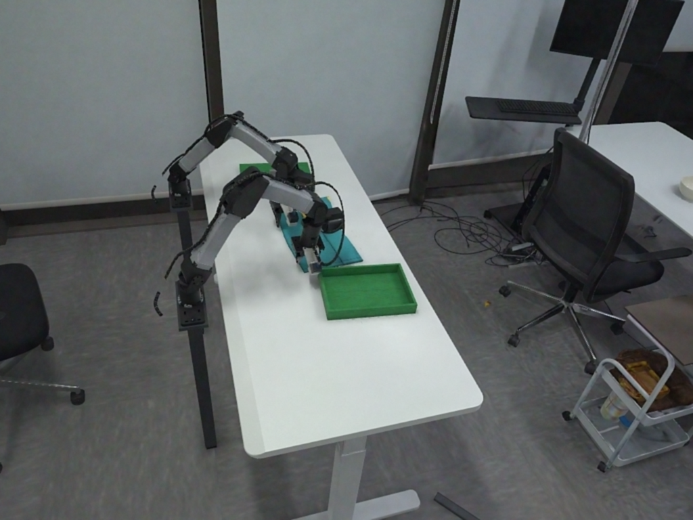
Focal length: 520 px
**Question:** Please report the distance between the lens and the box at (x=379, y=294).
**Answer:** 1.72m

**Question:** How far away does pixel (x=671, y=338) sit from the point where this was shot?
**Answer:** 1.81m

**Question:** How far into the scene is pixel (x=470, y=17), counting from the camera?
**Answer:** 2.78m

**Question:** How far is pixel (x=399, y=124) beyond pixel (x=468, y=447) as seen from the camera?
**Answer:** 1.02m

**Question:** What's the camera's distance to pixel (x=279, y=487)?
**Answer:** 1.98m

